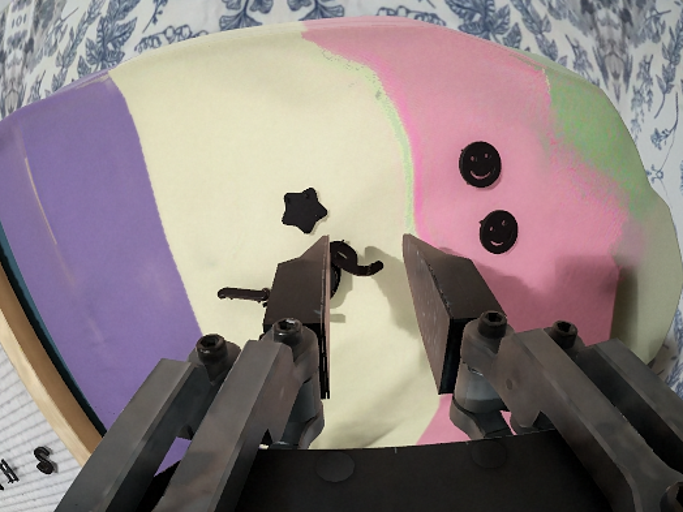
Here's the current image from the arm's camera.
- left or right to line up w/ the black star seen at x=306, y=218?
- left
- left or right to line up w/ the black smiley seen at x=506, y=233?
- right
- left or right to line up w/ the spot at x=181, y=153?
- left
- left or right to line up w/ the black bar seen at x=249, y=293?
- left
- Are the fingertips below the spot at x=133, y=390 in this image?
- no
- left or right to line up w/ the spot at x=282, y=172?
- left
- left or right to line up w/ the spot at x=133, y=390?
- left
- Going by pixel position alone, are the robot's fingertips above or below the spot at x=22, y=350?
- above
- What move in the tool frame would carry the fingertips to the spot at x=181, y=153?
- left by 6.9 cm, up by 2.7 cm, forward by 2.9 cm
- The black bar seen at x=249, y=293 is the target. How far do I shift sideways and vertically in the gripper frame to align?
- left by 4.2 cm, down by 2.3 cm
